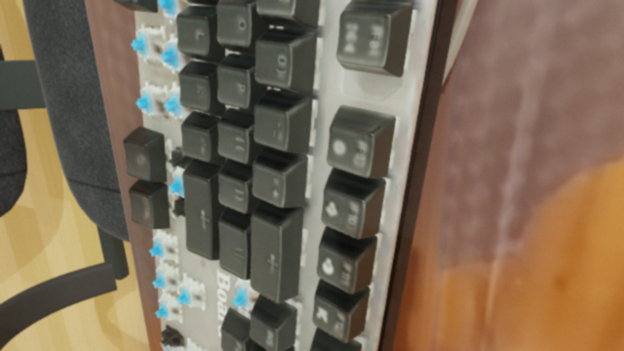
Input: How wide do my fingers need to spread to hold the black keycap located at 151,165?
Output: 18 millimetres.
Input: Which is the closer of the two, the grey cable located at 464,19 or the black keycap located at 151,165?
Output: The grey cable.
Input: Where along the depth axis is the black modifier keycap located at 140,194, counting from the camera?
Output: 184 millimetres.
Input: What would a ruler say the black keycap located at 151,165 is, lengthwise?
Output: 25 millimetres.
